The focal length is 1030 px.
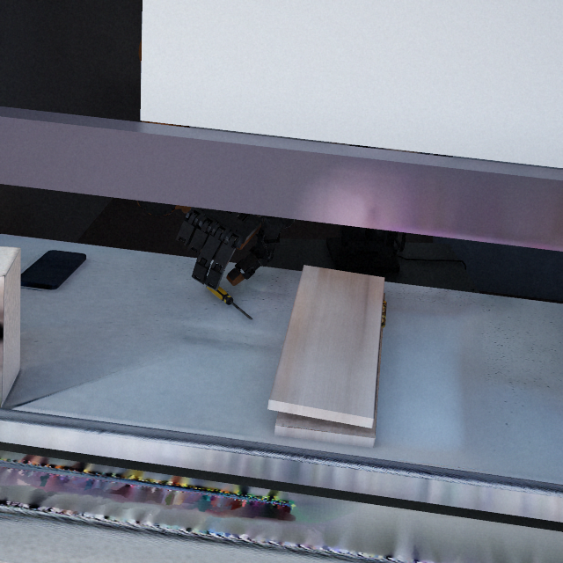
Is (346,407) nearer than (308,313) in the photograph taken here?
Yes

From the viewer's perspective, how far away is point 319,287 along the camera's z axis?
2032mm

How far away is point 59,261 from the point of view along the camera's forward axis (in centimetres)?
215.7

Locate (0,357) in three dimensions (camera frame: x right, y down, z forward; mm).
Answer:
(-440, 119, 1617)

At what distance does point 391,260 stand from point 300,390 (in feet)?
3.579

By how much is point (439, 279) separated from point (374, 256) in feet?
0.606

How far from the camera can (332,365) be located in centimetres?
175.6

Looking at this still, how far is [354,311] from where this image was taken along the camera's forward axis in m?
1.951

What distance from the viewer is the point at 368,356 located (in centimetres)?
179.9

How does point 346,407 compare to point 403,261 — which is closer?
point 346,407

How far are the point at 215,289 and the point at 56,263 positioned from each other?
0.358 m

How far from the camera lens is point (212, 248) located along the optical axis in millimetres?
1978

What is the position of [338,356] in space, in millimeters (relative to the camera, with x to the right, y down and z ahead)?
(98, 130, 1786)

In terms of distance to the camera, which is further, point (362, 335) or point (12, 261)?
point (362, 335)

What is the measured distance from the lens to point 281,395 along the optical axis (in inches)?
64.93

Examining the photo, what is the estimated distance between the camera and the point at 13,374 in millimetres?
1721

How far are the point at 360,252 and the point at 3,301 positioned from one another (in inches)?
51.93
